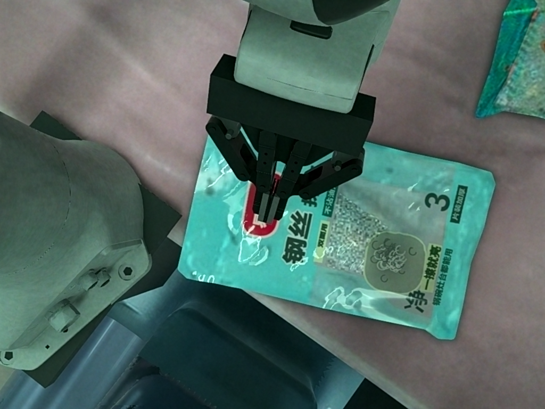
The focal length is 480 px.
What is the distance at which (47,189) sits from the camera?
0.291m

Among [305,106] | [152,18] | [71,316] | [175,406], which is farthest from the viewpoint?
[175,406]

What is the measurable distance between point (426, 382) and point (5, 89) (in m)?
0.512

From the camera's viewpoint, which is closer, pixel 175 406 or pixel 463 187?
pixel 463 187

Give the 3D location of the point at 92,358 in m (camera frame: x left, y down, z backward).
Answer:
(0.304, 0.260, -0.806)

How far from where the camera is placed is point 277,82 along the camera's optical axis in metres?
0.237

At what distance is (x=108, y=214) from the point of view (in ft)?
1.274

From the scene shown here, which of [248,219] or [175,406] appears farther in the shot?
[175,406]

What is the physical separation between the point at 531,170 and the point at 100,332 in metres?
0.688

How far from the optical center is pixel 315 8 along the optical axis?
16.9cm

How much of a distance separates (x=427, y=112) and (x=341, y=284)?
196 millimetres

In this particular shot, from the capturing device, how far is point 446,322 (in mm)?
462

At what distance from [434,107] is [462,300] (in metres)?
0.196

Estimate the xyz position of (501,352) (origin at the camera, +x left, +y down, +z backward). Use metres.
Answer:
(-0.224, 0.145, -0.467)

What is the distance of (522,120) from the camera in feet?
1.606

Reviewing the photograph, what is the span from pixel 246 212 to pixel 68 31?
264mm

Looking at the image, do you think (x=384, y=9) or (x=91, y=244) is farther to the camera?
(x=91, y=244)

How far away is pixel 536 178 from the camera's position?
0.484 metres

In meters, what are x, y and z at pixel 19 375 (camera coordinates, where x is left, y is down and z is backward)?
(0.420, 0.284, -0.792)

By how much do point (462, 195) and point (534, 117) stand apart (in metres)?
0.116

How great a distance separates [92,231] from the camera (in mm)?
368

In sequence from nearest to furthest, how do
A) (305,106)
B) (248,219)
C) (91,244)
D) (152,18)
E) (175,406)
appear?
(305,106), (91,244), (248,219), (152,18), (175,406)

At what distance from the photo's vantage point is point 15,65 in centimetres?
48.8
